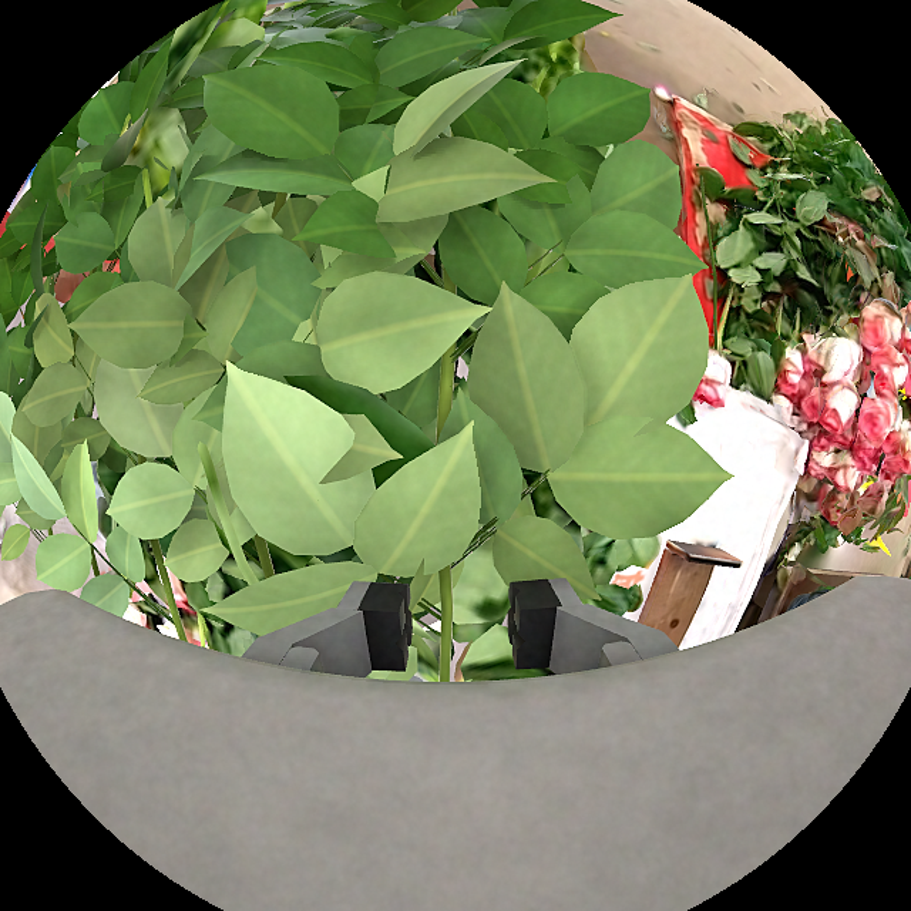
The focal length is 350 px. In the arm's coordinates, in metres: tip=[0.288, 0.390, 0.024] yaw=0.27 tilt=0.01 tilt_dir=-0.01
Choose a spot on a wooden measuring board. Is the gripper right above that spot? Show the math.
Wooden measuring board: at (672, 587)
Going straight down, the gripper lands at: (458, 572)
Offset right in the picture ≈ 0.234 m
Offset up in the picture ≈ -0.133 m
Picture right, in the arm's axes = (cos(yaw), sin(yaw)) = (cos(0.27), sin(0.27)) = (0.964, 0.267)
Picture up, in the arm's axes = (-sin(yaw), cos(yaw)) = (-0.267, 0.964)
Move = offset right * picture right + offset up * picture up = 0.234 * (0.964, 0.267) + (-0.133) * (-0.267, 0.964) = (0.261, -0.066) m
New position = tip + move = (0.288, 0.390) + (0.261, -0.066) = (0.549, 0.324) m
Distance to move = sqrt(0.261^2 + (-0.066)^2) = 0.269 m
Lined up (within 0.02 m)? 0.269 >= 0.02, so no
